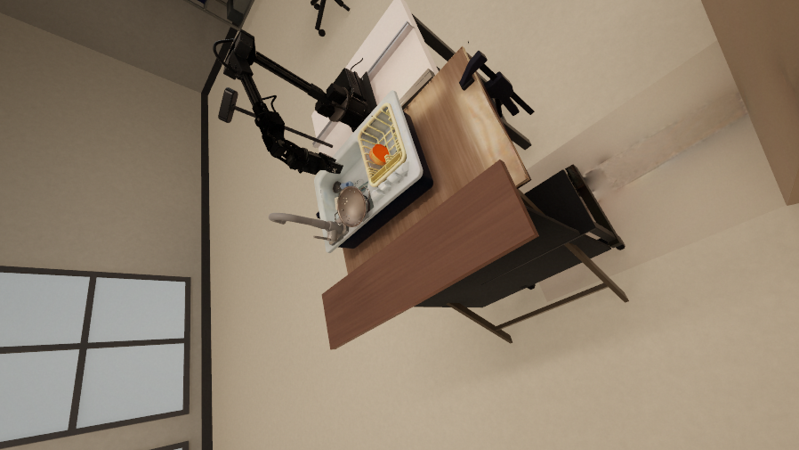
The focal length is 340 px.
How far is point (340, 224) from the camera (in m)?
0.90
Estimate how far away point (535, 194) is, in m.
1.04
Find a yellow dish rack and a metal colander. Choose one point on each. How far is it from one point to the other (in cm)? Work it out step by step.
Yellow dish rack: pixel (390, 169), depth ≈ 80.6 cm
Metal colander: pixel (356, 212), depth ≈ 88.1 cm
Offset across the image ≈ 13.1 cm
Depth offset = 88.1 − 80.6 = 7.5 cm
Distance = √(offset across the image² + depth offset²) = √(13.1² + 7.5²) = 15.1 cm
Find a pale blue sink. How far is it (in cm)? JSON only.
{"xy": [401, 196], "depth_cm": 80.8}
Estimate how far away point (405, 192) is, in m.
0.80
